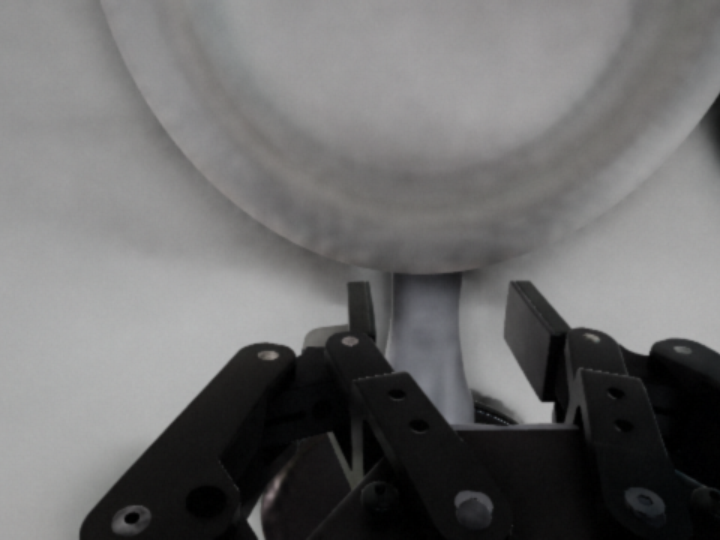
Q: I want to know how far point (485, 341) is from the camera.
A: 19.4 cm
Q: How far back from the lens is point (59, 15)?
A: 15.1 cm
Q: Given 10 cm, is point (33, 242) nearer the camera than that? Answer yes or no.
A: no
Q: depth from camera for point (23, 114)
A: 16.0 cm
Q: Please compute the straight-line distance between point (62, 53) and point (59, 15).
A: 1.0 cm
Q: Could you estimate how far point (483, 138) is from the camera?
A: 16.5 cm
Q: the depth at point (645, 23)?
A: 15.3 cm
